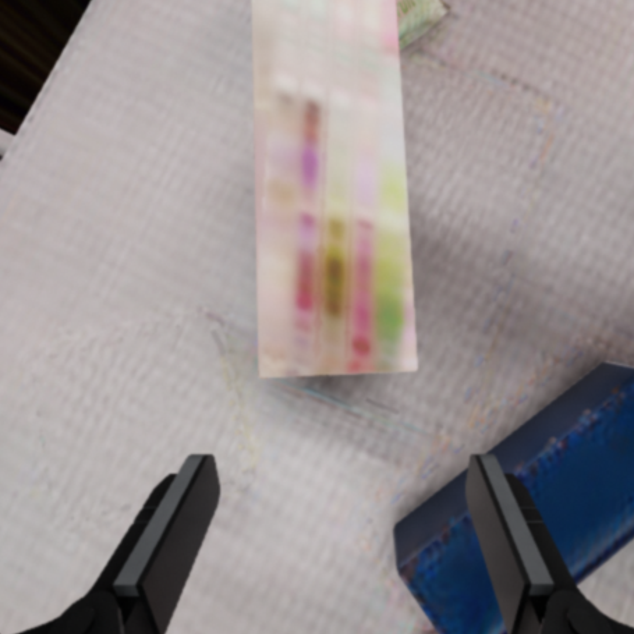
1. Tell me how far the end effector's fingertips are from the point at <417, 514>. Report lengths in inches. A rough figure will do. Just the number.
4
